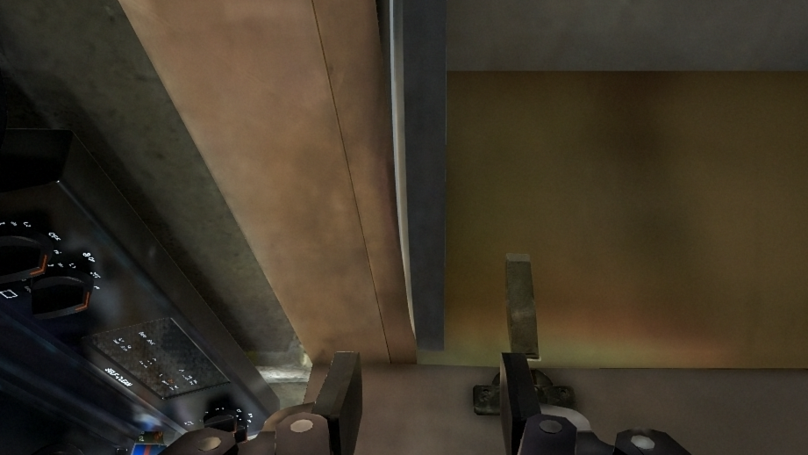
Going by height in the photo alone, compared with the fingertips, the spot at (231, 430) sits lower.
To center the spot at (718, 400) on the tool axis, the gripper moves 16.8 centimeters to the right and 9.4 centimeters down.
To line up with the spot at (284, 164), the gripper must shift left.
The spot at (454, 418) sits 32.9 centimeters from the camera.
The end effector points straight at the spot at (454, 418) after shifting 0.9 centimeters to the right and 9.8 centimeters down.
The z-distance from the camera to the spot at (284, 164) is 20.1 centimeters.
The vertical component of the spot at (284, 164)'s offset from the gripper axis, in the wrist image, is 6.0 centimeters up.
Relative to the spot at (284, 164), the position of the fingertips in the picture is lower.
